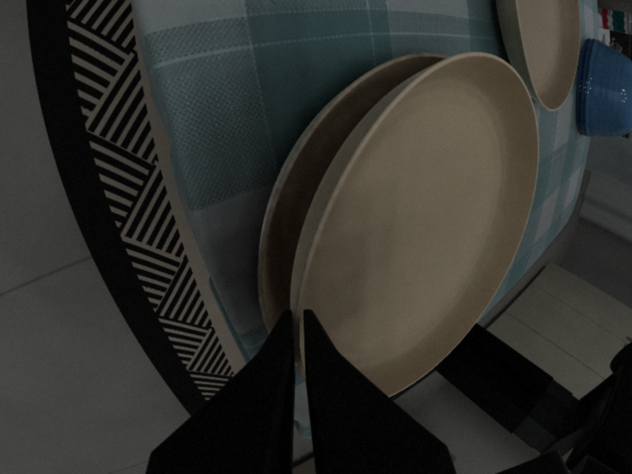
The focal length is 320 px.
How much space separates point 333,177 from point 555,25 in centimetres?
35.8

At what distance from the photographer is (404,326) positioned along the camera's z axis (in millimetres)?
198

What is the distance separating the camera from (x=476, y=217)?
19.7 centimetres

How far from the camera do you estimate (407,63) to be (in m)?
0.124

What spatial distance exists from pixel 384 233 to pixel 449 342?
12.7 centimetres

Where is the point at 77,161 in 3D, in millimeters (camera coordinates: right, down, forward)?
(-394, -124, 410)

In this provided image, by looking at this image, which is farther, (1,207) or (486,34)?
(1,207)

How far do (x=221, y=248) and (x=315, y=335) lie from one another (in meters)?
0.071

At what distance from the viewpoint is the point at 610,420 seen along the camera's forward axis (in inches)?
12.08

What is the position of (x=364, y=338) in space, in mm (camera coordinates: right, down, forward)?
(28, 59, 175)

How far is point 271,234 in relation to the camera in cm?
14.0

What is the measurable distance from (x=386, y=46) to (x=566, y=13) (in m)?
0.296

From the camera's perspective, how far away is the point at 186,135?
110mm

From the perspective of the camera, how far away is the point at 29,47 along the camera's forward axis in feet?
0.932

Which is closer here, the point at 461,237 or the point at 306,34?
the point at 306,34

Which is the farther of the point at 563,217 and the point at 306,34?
the point at 563,217

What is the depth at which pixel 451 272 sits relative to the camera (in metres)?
0.206

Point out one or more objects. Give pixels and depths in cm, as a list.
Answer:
- beige plate (420, 197): 15.0 cm
- blue bowl (586, 58): 28.6 cm
